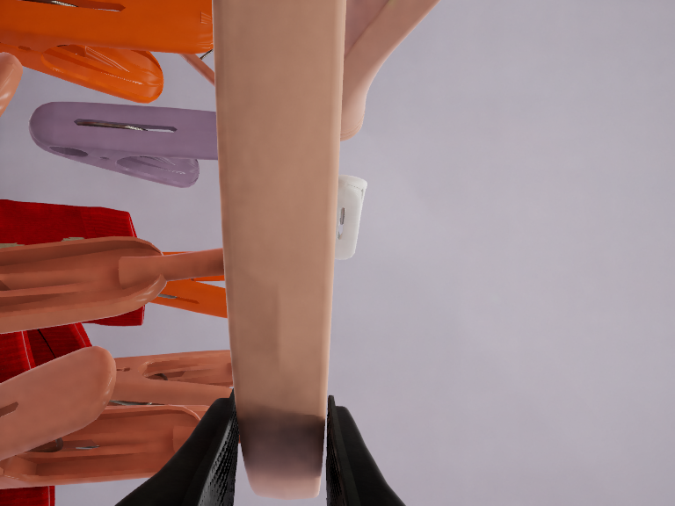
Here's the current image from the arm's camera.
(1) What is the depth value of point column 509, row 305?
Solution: 55.0 cm.
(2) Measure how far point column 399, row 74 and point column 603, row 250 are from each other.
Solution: 18.7 cm.
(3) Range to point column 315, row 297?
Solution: 10.4 cm.
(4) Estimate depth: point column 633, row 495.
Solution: 55.9 cm.
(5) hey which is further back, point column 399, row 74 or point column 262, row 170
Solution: Point column 399, row 74.
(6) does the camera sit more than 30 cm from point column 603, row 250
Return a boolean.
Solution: True
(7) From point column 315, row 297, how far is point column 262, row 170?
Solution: 2.0 cm.
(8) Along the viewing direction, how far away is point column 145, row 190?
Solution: 51.6 cm.
